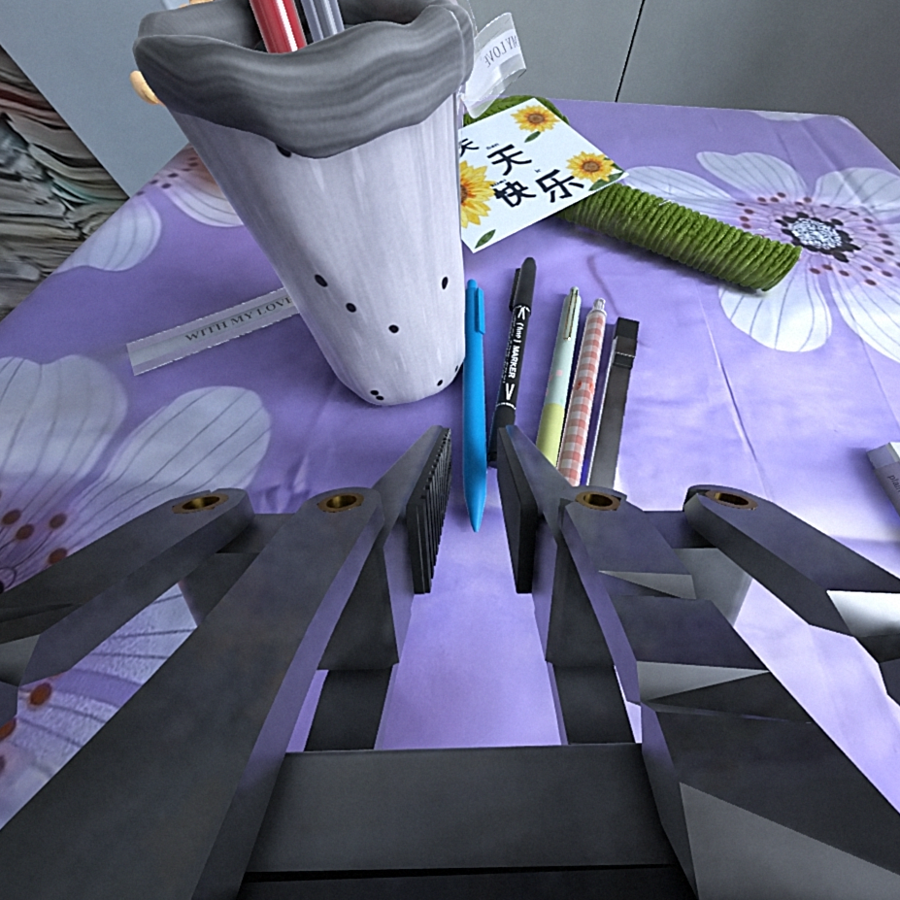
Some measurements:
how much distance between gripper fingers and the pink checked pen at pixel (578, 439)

Estimated at 4.7cm.

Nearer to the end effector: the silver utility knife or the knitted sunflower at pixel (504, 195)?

That's the silver utility knife.

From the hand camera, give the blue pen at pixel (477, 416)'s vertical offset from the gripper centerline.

Move 1.0cm up.

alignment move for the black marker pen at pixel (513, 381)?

That's 1.8cm right and 2.4cm up.

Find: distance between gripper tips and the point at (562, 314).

10.6cm from the fingertips.

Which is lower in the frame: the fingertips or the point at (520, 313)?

The fingertips are lower in the frame.

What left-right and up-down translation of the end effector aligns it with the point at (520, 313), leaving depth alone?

The move is 2.5cm right and 5.6cm up.

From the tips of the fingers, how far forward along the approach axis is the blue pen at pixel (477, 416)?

It's 2.5cm.

